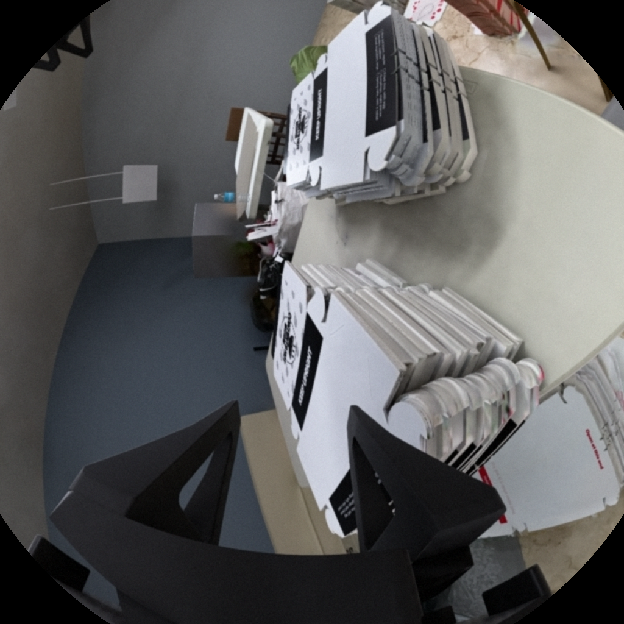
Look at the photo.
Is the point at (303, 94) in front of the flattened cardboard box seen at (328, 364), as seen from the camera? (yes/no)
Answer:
no
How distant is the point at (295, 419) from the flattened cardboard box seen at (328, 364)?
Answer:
The direct distance between the flattened cardboard box seen at (328, 364) and the point at (295, 419) works out to 157 mm.
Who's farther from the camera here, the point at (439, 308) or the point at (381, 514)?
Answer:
Of the point at (439, 308) and the point at (381, 514), the one with the larger depth is the point at (439, 308).
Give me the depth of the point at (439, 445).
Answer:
The distance from the camera to the point at (439, 445) is 129 mm.
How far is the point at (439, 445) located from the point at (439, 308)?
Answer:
The real-world distance between the point at (439, 445) and the point at (439, 308) is approximately 128 mm.
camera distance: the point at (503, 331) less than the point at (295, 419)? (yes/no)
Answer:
yes
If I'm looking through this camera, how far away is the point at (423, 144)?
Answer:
The point at (423, 144) sits 194 mm from the camera.
